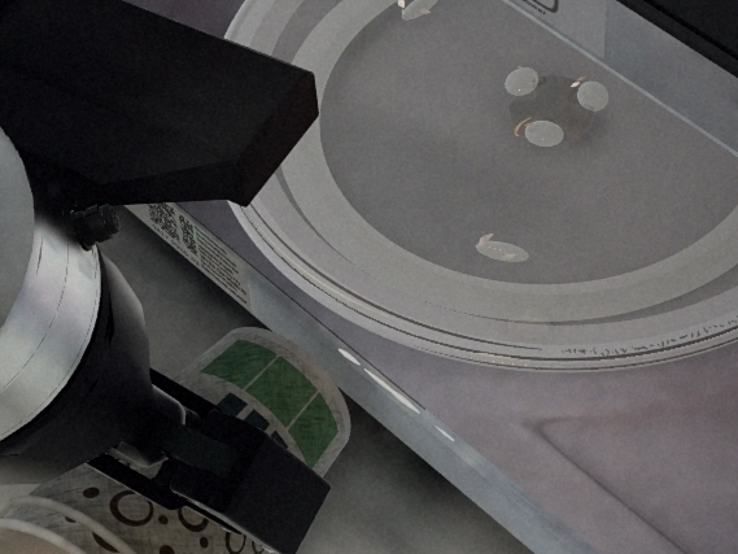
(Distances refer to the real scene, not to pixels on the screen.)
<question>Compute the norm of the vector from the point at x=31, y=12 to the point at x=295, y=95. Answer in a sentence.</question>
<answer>The distance of the point at x=31, y=12 from the point at x=295, y=95 is about 8.4 centimetres.</answer>
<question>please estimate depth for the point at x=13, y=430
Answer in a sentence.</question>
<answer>In camera coordinates, the point at x=13, y=430 has a depth of 54.6 centimetres.</answer>
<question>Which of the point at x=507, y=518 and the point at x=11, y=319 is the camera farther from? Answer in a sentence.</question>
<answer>Looking at the point at x=507, y=518 and the point at x=11, y=319, the one further back is the point at x=507, y=518.</answer>
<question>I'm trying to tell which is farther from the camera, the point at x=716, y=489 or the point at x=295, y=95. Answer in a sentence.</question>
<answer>Between the point at x=716, y=489 and the point at x=295, y=95, the object deeper in the scene is the point at x=716, y=489.</answer>
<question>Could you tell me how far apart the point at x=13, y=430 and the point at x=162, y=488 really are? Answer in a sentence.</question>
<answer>Taking depth into account, the point at x=13, y=430 and the point at x=162, y=488 are 10.3 centimetres apart.</answer>
